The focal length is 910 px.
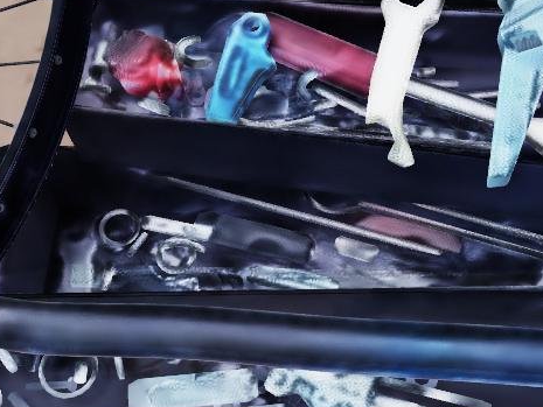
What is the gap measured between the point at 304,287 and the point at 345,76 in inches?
5.03

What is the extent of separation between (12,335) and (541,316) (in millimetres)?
248

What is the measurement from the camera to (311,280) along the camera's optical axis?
0.545 meters

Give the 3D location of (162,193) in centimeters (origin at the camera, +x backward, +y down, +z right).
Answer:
(-59.5, -0.7, -7.1)

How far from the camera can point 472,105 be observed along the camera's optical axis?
1.566 ft

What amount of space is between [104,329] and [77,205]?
264 millimetres

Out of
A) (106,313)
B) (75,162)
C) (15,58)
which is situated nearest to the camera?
(106,313)

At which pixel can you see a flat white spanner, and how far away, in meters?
(382, 88), 0.481 meters

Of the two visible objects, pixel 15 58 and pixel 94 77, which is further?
pixel 15 58

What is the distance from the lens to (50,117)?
1.585ft

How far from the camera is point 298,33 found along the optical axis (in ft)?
1.671

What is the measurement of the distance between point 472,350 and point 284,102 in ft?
0.677

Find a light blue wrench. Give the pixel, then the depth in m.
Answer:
(530, 35), 0.484 m

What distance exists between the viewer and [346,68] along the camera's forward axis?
0.496m

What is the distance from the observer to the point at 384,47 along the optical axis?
0.494 m

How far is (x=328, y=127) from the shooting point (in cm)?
48.8

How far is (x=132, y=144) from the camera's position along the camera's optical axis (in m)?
0.514

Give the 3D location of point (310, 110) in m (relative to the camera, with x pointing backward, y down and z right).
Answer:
(-0.532, -0.053, 0.022)
